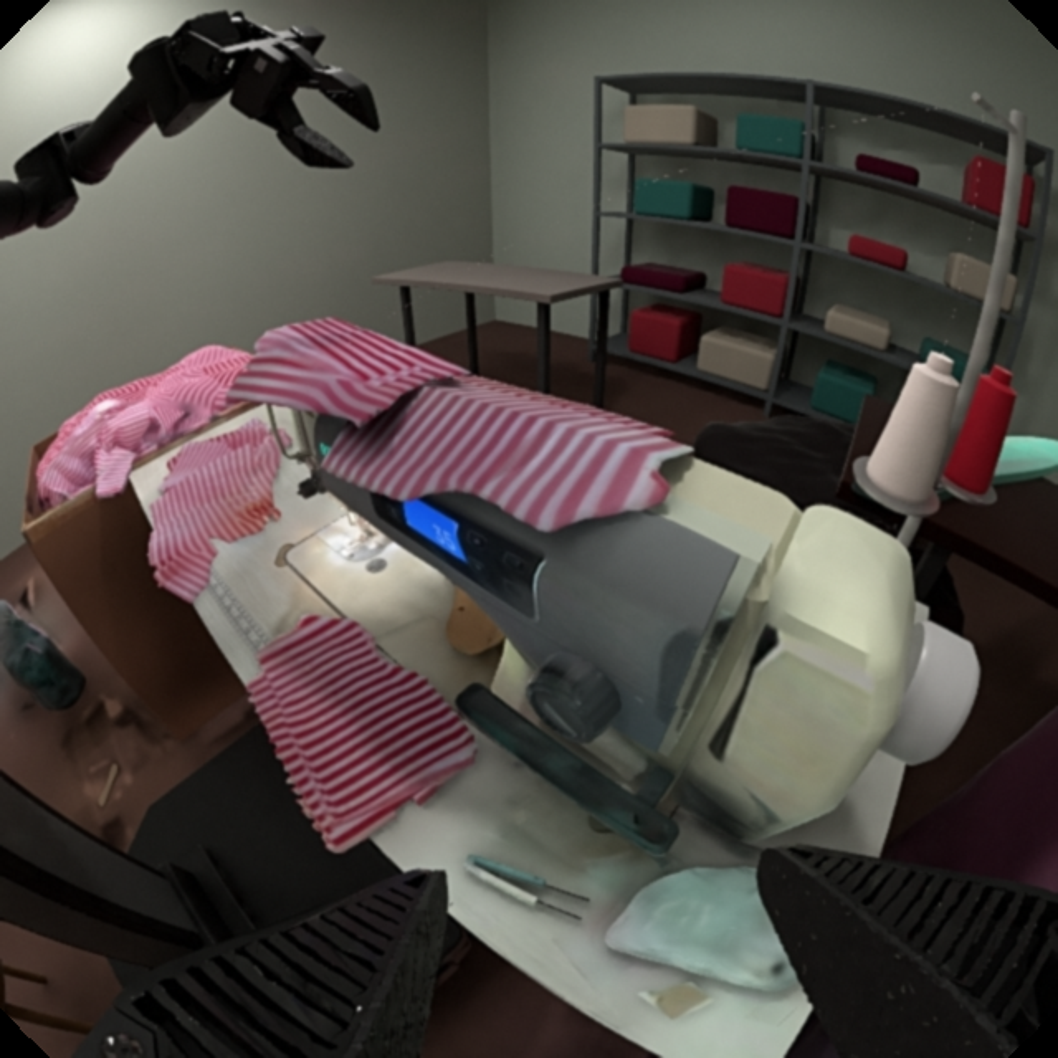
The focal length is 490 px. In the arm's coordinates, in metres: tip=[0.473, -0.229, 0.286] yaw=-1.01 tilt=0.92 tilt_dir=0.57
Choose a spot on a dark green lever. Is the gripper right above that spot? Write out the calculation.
Dark green lever: at (564, 774)
Spot straight below the gripper: (553, 945)
Offset right in the image: about 0.007 m
Offset up in the image: about 0.109 m
Image right, in the arm's axes = (cos(yaw), sin(yaw)) = (cos(-1.01), sin(-1.01)) = (0.532, -0.847)
Image up, in the arm's axes = (-sin(yaw), cos(yaw)) = (0.847, 0.532)
Move = offset right * image right + offset up * image up = 0.007 * (0.532, -0.847) + 0.109 * (0.847, 0.532) = (0.096, 0.052) m
Goal = tip + move = (0.473, -0.229) + (0.096, 0.052) = (0.569, -0.177) m
Distance to move = sqrt(0.096^2 + 0.052^2) = 0.109 m
Lined up (within 0.02 m)? 0.109 >= 0.02, so no
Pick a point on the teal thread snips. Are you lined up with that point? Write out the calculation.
Teal thread snips: at (528, 878)
Spot straight below the gripper: (553, 945)
Offset right in the image: about -0.017 m
Offset up in the image: about 0.050 m
Image right, in the arm's axes = (cos(yaw), sin(yaw)) = (cos(-1.01), sin(-1.01)) = (0.532, -0.847)
Image up, in the arm's axes = (-sin(yaw), cos(yaw)) = (0.847, 0.532)
Move = offset right * image right + offset up * image up = -0.017 * (0.532, -0.847) + 0.050 * (0.847, 0.532) = (0.033, 0.041) m
Goal = tip + move = (0.473, -0.229) + (0.033, 0.041) = (0.506, -0.188) m
Distance to move = sqrt(0.033^2 + 0.041^2) = 0.053 m
Lined up (within 0.02 m)? 0.053 >= 0.02, so no
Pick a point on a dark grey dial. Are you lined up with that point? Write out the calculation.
Dark grey dial: at (569, 695)
Spot straight below the gripper: (553, 945)
Offset right in the image: about 0.007 m
Offset up in the image: about 0.128 m
Image right, in the arm's axes = (cos(yaw), sin(yaw)) = (cos(-1.01), sin(-1.01)) = (0.532, -0.847)
Image up, in the arm's axes = (-sin(yaw), cos(yaw)) = (0.847, 0.532)
Move = offset right * image right + offset up * image up = 0.007 * (0.532, -0.847) + 0.128 * (0.847, 0.532) = (0.112, 0.062) m
Goal = tip + move = (0.473, -0.229) + (0.112, 0.062) = (0.585, -0.167) m
Distance to move = sqrt(0.112^2 + 0.062^2) = 0.128 m
Lined up (within 0.02 m)? 0.128 >= 0.02, so no
